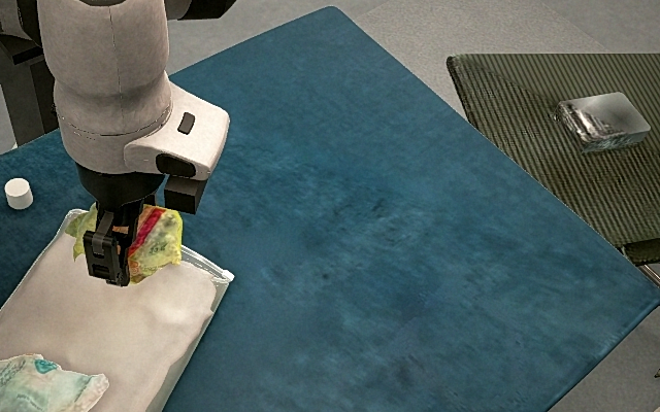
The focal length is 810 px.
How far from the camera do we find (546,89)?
1.533 meters

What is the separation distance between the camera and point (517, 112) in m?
1.485

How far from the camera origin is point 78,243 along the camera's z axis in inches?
30.57

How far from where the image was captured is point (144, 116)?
0.604 m

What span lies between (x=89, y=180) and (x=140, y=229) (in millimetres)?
120

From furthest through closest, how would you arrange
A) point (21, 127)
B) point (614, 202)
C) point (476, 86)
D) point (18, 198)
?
point (476, 86)
point (614, 202)
point (21, 127)
point (18, 198)

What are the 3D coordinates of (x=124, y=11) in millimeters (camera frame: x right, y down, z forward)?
(-133, -126, 525)

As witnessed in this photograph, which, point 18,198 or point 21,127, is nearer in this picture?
point 18,198

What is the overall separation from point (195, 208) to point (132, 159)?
0.064 meters

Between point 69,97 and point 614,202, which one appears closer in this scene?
point 69,97

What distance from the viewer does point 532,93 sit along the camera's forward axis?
1.521 m

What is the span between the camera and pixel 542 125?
1475mm

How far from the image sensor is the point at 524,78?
154.2 cm

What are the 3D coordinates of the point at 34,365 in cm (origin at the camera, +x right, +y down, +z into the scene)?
(-26.8, 14.4, 73.5)

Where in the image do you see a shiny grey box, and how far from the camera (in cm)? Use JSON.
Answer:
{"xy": [585, 126], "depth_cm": 144.4}

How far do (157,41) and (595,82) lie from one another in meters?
1.188

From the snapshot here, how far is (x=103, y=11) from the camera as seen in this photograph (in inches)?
20.47

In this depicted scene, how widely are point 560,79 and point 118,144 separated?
113.5 centimetres
